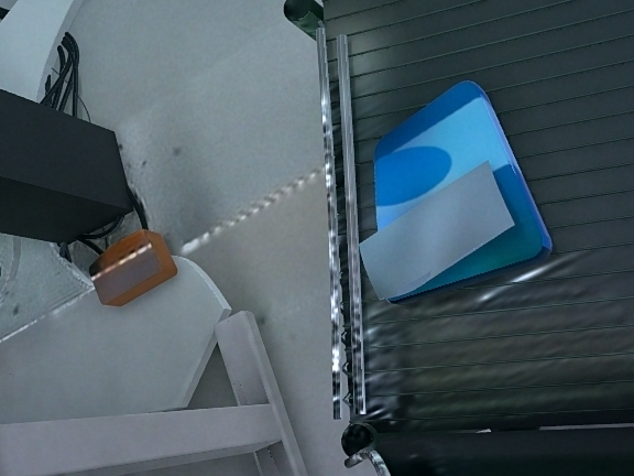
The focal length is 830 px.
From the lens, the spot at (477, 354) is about 55.9 centimeters away.
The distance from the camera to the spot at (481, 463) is 49.5 centimeters.
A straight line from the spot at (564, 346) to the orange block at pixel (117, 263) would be 81.7 centimeters long.
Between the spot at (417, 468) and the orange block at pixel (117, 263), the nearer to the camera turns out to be the spot at (417, 468).
